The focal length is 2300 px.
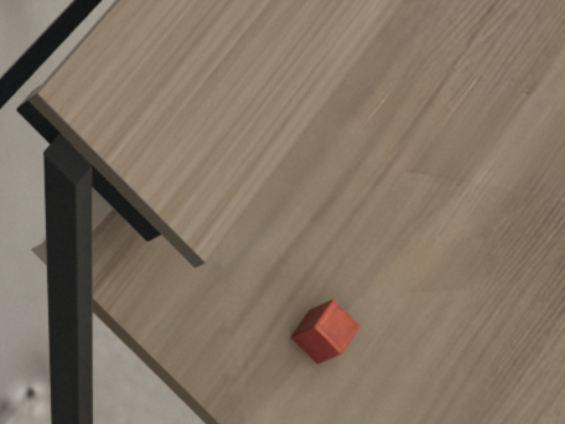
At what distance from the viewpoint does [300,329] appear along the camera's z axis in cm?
162.0

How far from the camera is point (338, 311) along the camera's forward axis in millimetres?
1616

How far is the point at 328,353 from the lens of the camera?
161.4 cm

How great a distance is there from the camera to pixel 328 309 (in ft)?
5.287

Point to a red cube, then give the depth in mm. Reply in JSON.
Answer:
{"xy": [328, 321], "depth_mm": 1608}

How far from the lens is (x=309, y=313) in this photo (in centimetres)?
163.4

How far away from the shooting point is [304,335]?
1614 mm
